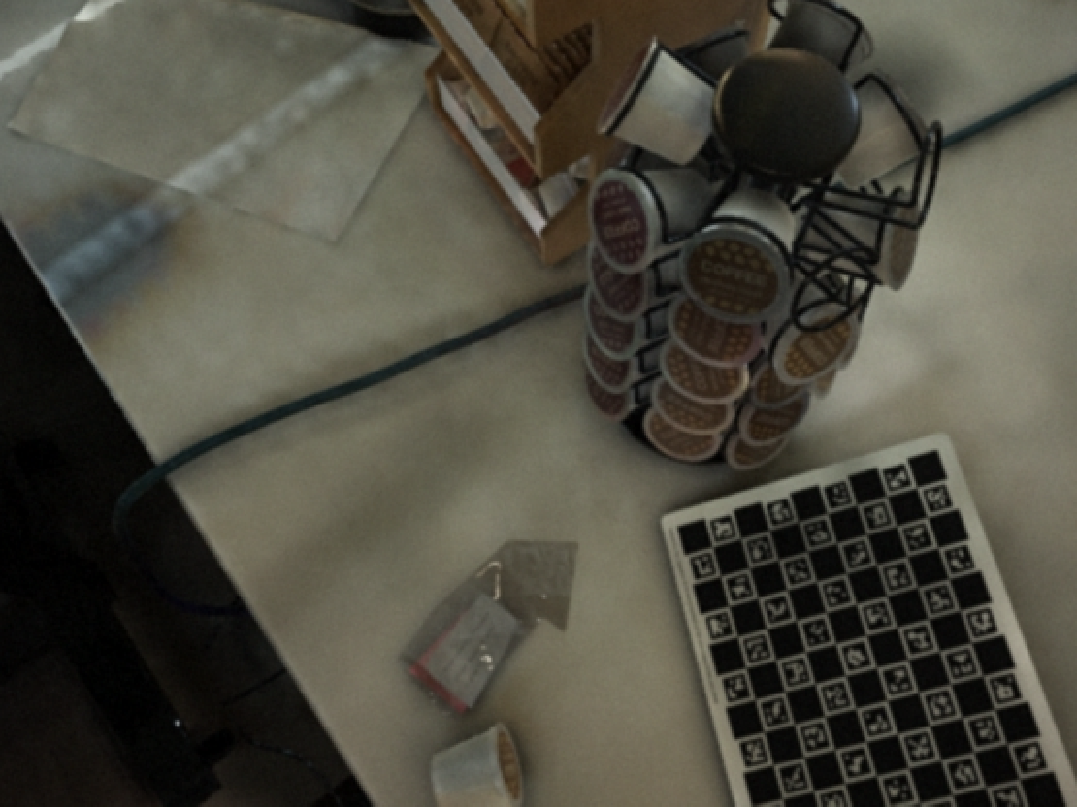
How far away from the viewer does the coffee pod carousel sit (inches)?
18.1 in
Please estimate the real-world length of the flat rectangular sheet, taking its longest visible dimension. Report lengths in inches.
11.2 in
If you stretched a string from the flat rectangular sheet at pixel (x=109, y=94) straight to the checkered calibration board at pixel (x=804, y=613), how long would it be (inches)?
25.9 in
the depth at the flat rectangular sheet (inches)?
33.4 in
